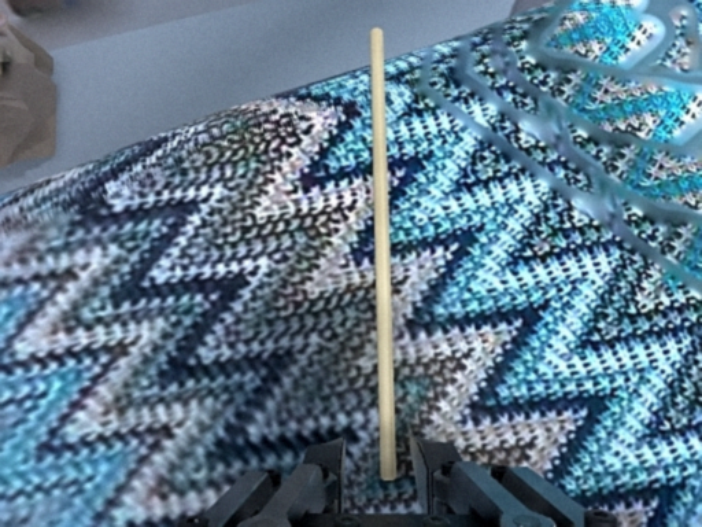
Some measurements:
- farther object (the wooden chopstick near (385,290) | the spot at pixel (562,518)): the wooden chopstick near (385,290)
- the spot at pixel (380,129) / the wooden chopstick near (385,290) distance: 7.2 centimeters
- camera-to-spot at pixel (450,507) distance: 15.4 centimeters
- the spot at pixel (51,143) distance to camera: 77.8 centimeters
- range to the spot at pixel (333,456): 17.9 centimeters
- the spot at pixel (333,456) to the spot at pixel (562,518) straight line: 7.9 centimeters
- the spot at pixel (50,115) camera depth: 77.9 centimeters
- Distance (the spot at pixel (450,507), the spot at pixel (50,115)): 80.4 centimeters
